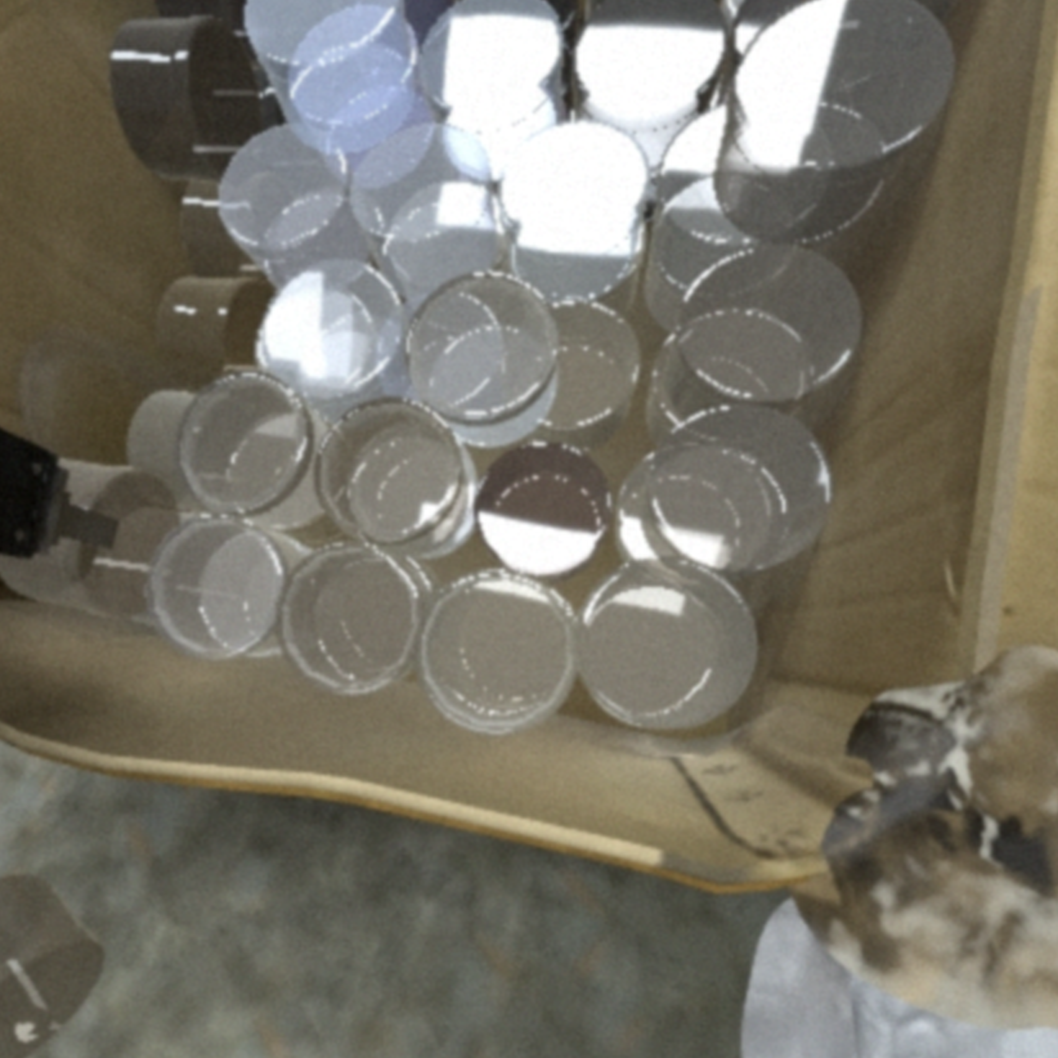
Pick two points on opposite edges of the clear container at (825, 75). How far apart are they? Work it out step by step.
Actual size: about 9.5 cm
Opposite edges: (741, 54), (900, 167)
Size in pixels = sqrt((900 - 741)^2 + (167 - 54)^2) = 195 px
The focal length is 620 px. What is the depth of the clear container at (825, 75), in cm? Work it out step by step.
Distance = focal length * actual size / size in pixels = 620 * 9.5 / 195 = 30.2 cm
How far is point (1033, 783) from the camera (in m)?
0.160
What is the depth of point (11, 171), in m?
0.361
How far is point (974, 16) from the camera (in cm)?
27.5
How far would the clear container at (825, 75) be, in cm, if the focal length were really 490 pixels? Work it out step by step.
Distance = focal length * actual size / size in pixels = 490 * 9.5 / 195 = 23.9 cm
